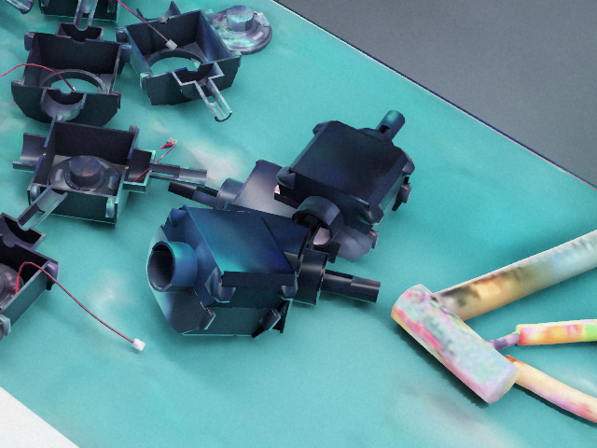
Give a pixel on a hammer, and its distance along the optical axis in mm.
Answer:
(458, 354), 828 mm

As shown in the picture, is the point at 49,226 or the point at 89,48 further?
the point at 89,48

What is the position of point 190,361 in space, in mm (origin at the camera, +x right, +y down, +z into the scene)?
(-62, 80, 834)

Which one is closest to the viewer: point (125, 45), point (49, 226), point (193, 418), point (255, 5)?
point (193, 418)

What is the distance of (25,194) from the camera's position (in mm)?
910

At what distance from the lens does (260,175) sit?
908mm

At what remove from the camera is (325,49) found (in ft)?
3.401

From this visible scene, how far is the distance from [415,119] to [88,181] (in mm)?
239

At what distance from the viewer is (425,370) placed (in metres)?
0.847

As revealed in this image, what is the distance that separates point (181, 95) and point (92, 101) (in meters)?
0.067

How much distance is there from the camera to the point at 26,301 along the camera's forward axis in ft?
2.731

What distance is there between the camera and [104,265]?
0.877 m

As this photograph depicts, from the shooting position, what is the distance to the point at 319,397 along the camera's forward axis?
2.711 feet

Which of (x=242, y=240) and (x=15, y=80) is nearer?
(x=242, y=240)

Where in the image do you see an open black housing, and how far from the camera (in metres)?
(22,257), 0.845 metres

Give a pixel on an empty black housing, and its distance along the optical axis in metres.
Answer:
(90, 61), 0.982 metres

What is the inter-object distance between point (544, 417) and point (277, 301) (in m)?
0.169

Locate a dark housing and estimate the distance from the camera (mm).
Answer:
(237,263), 800 mm

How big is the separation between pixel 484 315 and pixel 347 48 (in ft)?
0.838

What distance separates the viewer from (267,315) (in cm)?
83.0

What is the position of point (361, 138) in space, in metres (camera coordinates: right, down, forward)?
(0.039, -0.053, 0.896)
